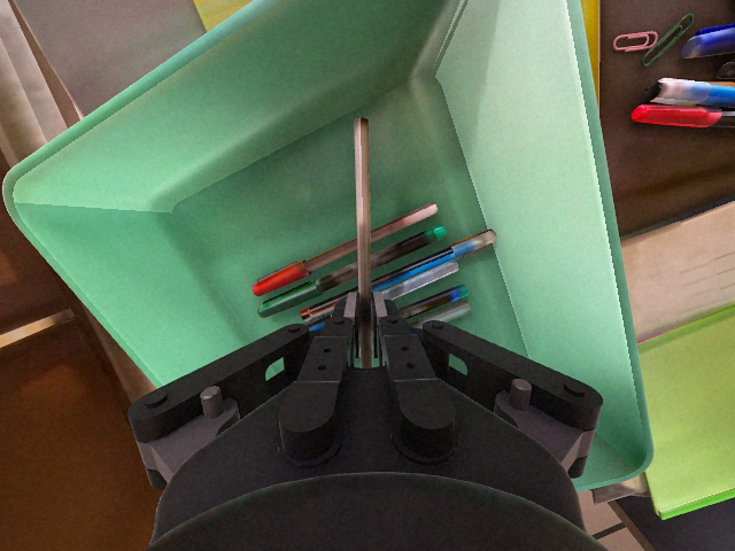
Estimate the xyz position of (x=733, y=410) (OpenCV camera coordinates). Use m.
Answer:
(0.313, 0.116, 0.226)

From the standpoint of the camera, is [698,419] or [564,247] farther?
[698,419]

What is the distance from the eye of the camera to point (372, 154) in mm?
168

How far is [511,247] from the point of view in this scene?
16.9 centimetres

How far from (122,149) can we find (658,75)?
30.4 centimetres

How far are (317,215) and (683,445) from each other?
14.87 inches

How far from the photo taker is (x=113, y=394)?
888 mm

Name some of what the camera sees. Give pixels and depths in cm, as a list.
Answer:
- long pen (365, 260): 14.7 cm
- blue pen (401, 272): 18.3 cm
- dark marker (439, 230): 17.5 cm
- pinkish-brown pen (380, 231): 17.5 cm

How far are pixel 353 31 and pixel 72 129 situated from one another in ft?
0.390

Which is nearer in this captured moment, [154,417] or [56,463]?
[154,417]

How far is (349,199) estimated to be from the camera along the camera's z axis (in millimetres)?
176

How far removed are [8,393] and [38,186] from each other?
94.6cm

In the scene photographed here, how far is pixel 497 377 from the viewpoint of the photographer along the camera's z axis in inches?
3.30

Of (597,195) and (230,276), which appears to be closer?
(597,195)

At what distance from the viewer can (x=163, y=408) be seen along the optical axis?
6.9cm

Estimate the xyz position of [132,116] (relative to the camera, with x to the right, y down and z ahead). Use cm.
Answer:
(-9.4, -6.4, 10.6)

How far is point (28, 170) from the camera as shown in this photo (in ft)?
0.366

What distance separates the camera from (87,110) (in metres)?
0.166
